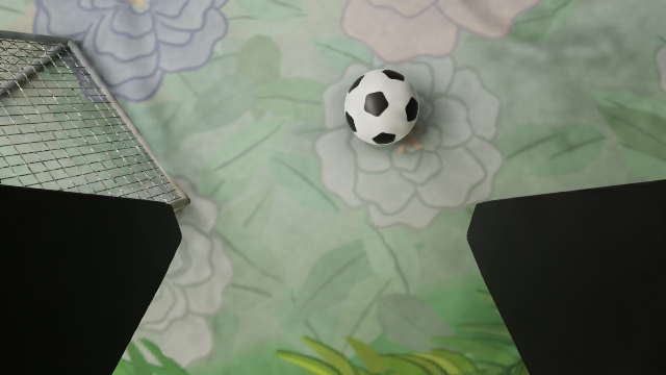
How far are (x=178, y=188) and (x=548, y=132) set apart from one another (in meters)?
0.193

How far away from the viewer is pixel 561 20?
199mm

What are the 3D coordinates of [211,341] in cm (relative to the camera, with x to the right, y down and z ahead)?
(-6.0, 7.5, 18.0)

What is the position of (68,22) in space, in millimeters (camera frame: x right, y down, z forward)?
(-143, -89, 198)

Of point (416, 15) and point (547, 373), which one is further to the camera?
point (416, 15)

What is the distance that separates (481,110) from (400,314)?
11.3cm

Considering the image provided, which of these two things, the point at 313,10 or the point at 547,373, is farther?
the point at 313,10

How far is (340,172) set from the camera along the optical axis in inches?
7.48

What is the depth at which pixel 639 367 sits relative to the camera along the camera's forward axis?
0.144 feet

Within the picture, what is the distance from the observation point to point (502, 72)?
194 mm

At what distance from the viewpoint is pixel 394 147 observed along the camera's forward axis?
191 millimetres

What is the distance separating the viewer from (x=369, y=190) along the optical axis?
0.189 meters

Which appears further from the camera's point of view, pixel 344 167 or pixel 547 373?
pixel 344 167

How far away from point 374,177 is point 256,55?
0.091 m

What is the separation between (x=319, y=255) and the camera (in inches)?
7.29

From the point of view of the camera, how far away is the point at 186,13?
0.654ft

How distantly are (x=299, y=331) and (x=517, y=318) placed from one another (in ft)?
0.429

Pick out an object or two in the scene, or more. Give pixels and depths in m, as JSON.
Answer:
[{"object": "soccer ball", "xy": [389, 117], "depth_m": 0.159}, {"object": "white goal", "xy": [19, 36], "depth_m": 0.173}]
